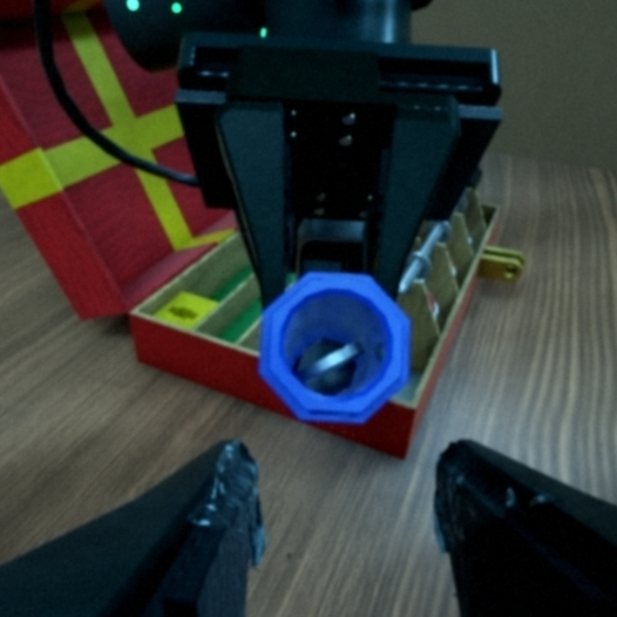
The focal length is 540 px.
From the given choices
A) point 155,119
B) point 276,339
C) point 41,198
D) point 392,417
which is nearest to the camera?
point 276,339

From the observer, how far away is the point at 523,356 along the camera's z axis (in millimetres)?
384

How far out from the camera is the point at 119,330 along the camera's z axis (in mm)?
388

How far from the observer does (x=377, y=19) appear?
18.4 centimetres

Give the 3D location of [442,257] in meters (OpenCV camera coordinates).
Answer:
(0.090, -0.034, 0.364)

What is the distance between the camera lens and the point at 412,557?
0.25 meters

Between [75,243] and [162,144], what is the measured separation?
15.0cm

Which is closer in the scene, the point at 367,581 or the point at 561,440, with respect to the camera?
the point at 367,581

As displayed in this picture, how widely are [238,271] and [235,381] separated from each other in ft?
0.47

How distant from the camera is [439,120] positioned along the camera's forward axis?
0.16m

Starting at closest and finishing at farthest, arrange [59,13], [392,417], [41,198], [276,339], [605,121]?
[276,339], [392,417], [41,198], [59,13], [605,121]

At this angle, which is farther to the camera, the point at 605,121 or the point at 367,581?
the point at 605,121

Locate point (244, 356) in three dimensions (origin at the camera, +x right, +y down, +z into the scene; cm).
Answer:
(-3.7, 2.7, 30.9)

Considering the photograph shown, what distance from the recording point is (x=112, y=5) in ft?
0.77

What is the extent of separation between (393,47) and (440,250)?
0.675 feet

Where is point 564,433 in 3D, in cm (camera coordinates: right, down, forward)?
(15.4, 7.5, 32.4)

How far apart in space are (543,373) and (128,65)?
1.242 ft

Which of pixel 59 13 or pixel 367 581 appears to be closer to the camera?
pixel 367 581

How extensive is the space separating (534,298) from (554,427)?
150mm

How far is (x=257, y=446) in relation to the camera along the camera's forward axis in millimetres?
305

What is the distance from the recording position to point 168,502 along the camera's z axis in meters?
0.06

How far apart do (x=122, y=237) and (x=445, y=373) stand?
247 mm

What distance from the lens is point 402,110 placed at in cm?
16.0
